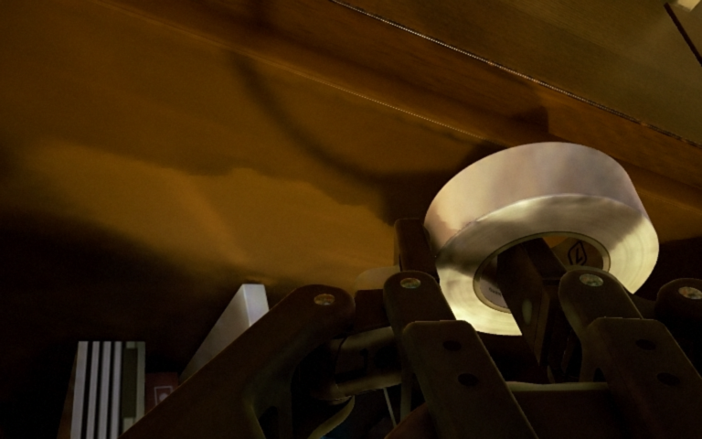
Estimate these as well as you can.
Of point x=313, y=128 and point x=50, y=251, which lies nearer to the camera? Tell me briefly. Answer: I'd say point x=313, y=128.
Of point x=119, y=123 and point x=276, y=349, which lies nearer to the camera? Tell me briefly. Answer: I'd say point x=276, y=349.
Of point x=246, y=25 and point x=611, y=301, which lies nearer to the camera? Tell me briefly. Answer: I'd say point x=611, y=301.
